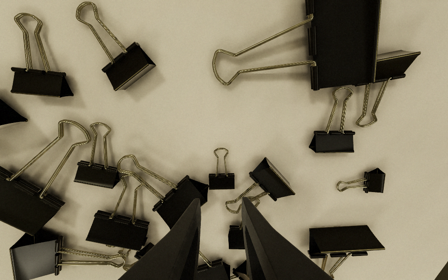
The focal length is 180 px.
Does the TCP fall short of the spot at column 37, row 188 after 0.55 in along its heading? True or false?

True

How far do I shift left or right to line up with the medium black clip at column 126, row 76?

Left by 2.0 in

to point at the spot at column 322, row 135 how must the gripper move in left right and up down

Right by 2.7 in, up by 1.3 in

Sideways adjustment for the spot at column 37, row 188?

Left by 5.3 in

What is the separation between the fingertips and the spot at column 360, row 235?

5.6 in

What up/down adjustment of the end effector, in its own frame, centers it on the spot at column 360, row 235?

Down by 2.5 in

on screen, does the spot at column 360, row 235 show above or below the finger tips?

Below

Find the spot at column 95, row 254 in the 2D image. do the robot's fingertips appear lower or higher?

Higher

